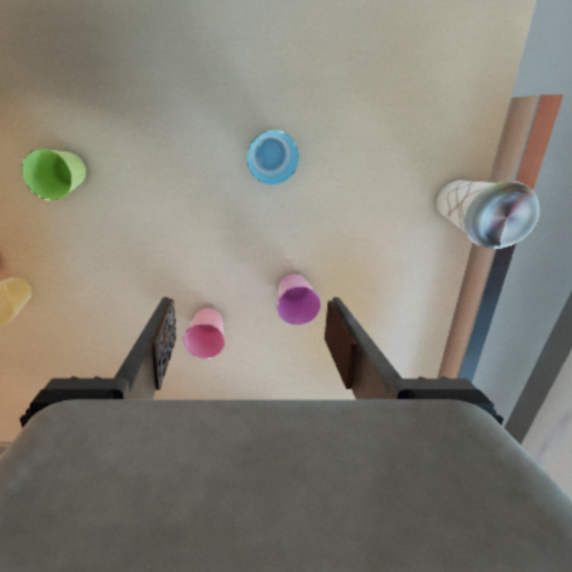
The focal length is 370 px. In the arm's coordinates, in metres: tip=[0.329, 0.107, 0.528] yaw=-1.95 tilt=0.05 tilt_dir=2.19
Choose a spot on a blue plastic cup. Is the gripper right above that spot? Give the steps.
Blue plastic cup: pixel (269, 168)
Going straight down, the gripper lands at: (248, 186)
Gap right in the picture ≈ 0.033 m
Gap up in the picture ≈ 0.036 m
Picture right, in the arm's axes = (cos(yaw), sin(yaw)) = (cos(-1.95), sin(-1.95)) = (-0.370, -0.929)
Picture up, in the arm's axes = (-sin(yaw), cos(yaw)) = (0.929, -0.370)
Move = gap right × picture right + gap up × picture up = 0.033 × (-0.370, -0.929) + 0.036 × (0.929, -0.370) = (0.021, -0.044) m
Goal = tip + move = (0.329, 0.107) + (0.021, -0.044) = (0.350, 0.063) m
Distance to move = √(0.021² + (-0.044)²) = 0.049 m
Lined up (within 0.02 m)? 0.049 ≥ 0.02, so no
